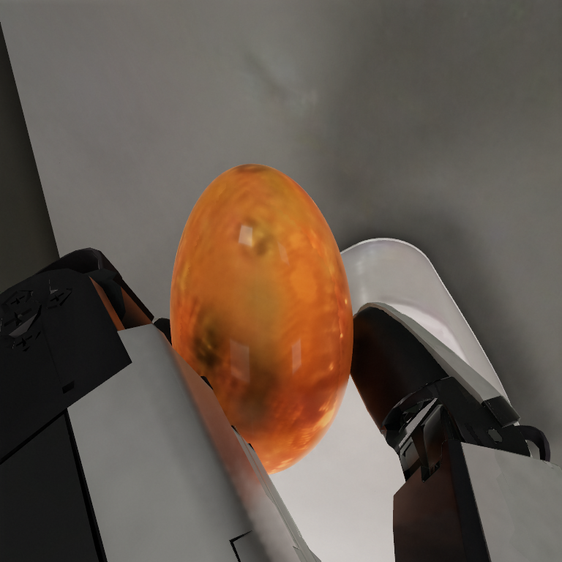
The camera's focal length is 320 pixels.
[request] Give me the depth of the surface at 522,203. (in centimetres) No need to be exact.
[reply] 21
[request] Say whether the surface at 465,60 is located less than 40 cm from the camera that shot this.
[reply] yes
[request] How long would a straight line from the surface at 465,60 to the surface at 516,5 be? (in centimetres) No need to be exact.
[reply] 3
